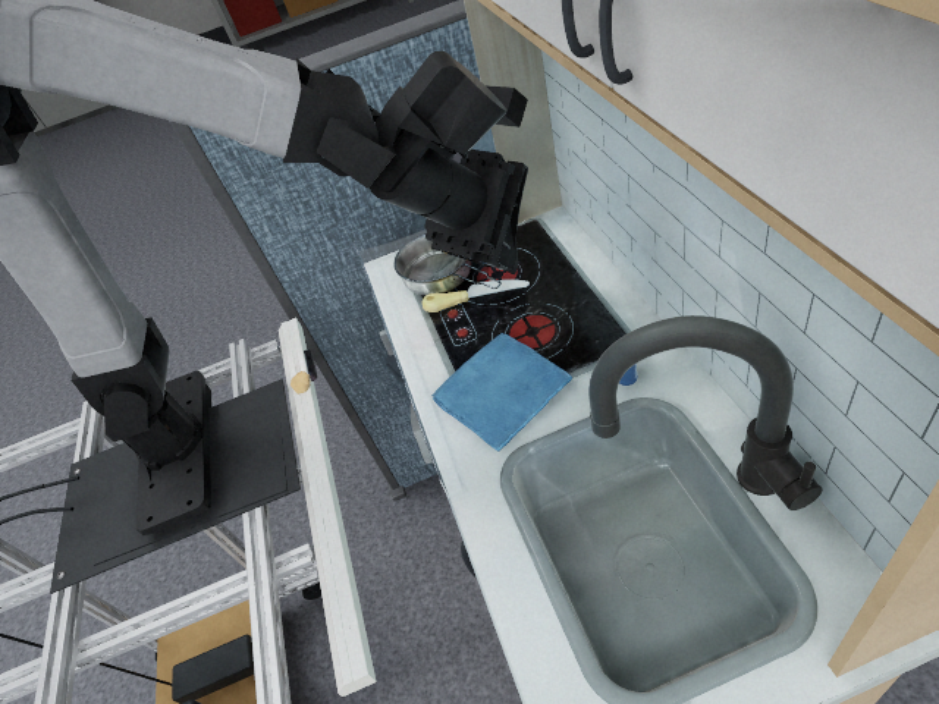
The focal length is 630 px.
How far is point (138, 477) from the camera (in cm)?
64.9
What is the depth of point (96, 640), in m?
0.58
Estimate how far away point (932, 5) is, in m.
0.15
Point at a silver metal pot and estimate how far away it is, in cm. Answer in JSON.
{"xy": [417, 270], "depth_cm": 81.6}
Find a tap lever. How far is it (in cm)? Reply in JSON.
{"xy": [800, 497], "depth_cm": 46.4}
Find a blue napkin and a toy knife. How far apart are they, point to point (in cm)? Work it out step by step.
Blue napkin: at (495, 417), depth ≈ 62.1 cm
Toy knife: at (430, 301), depth ≈ 74.7 cm
Difference across the image ≈ 14.4 cm
Depth difference = 74.7 − 62.1 = 12.6 cm
Total distance = √(difference across the image² + depth difference²) = √(14.4² + 12.6²) = 19.1 cm
